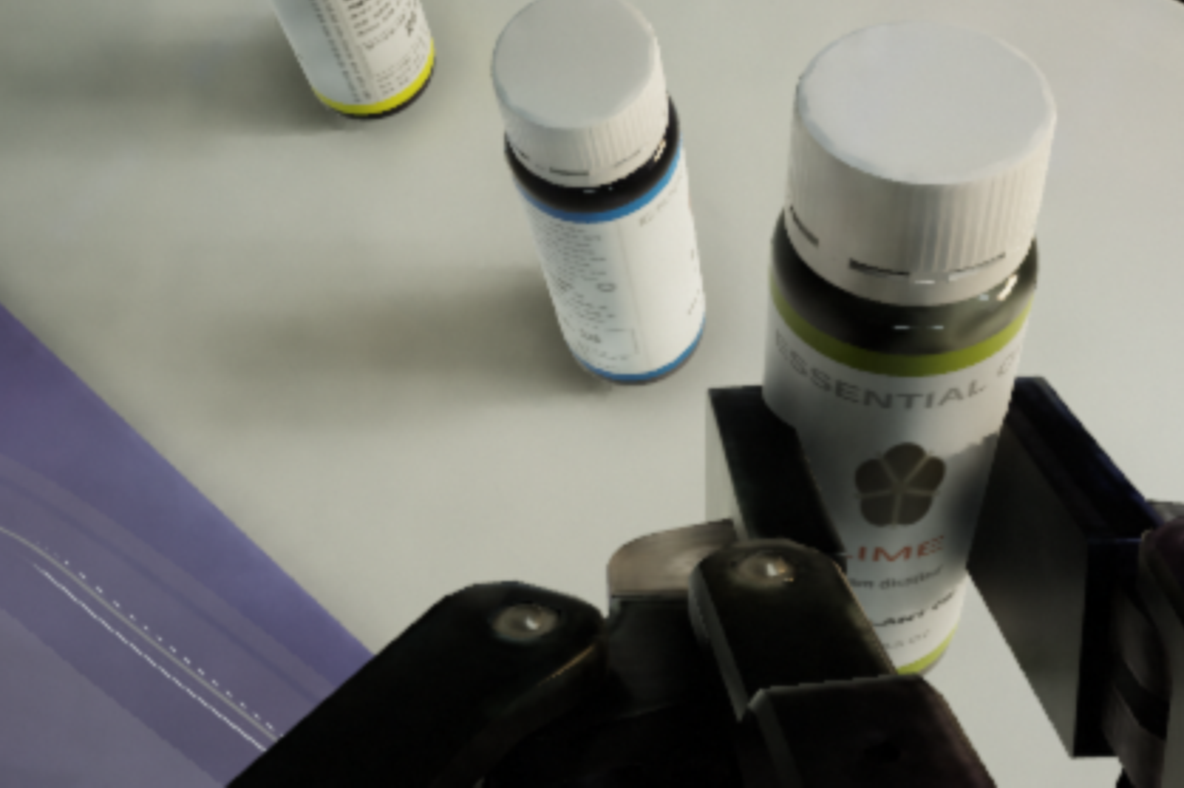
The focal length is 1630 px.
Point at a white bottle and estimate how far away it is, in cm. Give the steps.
Position in the image: (610, 265)
Edges: (541, 266), (693, 229)
Apparent span = sqrt((693 - 541)^2 + (266 - 229)^2) = 156 px
Physical span ≈ 2.3 cm
Depth = focal length * physical span / apparent span = 1630 * 2.3 / 156 = 24.0 cm
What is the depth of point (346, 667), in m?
0.253
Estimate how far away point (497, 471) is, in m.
0.265
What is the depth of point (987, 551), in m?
0.163
